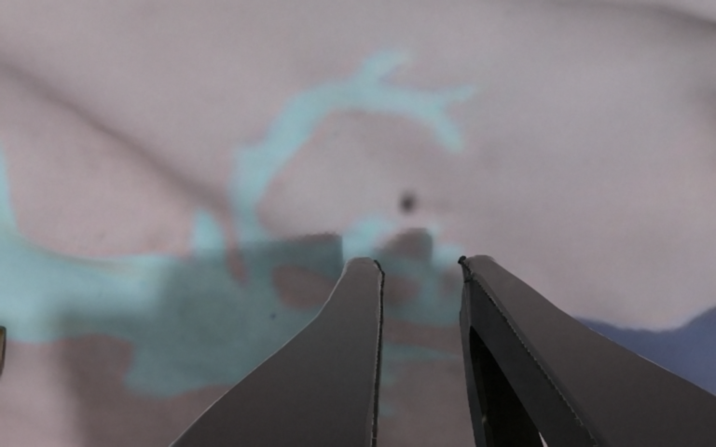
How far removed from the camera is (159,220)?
166 mm

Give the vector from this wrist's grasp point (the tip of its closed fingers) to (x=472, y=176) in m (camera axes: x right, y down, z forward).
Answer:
(0.013, -0.020, 0.021)

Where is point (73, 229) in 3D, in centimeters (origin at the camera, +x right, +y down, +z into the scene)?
(-6.1, 0.1, 16.0)

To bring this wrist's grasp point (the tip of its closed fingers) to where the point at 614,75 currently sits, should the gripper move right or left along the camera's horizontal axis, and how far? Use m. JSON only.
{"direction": "right", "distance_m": 0.040}

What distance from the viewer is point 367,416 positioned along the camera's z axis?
0.069 m

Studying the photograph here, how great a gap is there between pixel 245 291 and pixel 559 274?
2.85 inches

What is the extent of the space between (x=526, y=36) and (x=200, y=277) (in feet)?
0.292

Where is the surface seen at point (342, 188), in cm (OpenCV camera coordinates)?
(-0.3, -0.7, 15.6)

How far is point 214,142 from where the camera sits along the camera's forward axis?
146 millimetres

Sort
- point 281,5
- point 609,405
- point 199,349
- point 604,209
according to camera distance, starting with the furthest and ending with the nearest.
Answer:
point 199,349 > point 604,209 > point 281,5 > point 609,405

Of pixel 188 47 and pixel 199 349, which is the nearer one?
pixel 188 47

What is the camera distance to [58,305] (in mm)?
175

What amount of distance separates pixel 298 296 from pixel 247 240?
1.9 centimetres

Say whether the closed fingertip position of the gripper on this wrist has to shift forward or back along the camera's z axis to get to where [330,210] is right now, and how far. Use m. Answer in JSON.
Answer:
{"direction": "forward", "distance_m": 0.025}

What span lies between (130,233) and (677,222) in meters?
0.120

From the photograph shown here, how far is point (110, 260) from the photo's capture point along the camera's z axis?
165 mm

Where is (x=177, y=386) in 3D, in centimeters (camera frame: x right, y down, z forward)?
(-4.6, 4.2, 18.8)

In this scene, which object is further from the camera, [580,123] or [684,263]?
[684,263]

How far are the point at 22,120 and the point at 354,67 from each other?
6.9 centimetres

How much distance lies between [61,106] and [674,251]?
0.442 feet

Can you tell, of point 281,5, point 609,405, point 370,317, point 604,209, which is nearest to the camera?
point 609,405

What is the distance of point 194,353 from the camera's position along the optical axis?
179 millimetres

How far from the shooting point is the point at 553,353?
84mm

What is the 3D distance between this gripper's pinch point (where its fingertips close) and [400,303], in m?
0.041

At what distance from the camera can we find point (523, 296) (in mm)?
104

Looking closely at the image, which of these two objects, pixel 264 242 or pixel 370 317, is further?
pixel 264 242

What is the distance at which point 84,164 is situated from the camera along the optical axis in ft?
0.521
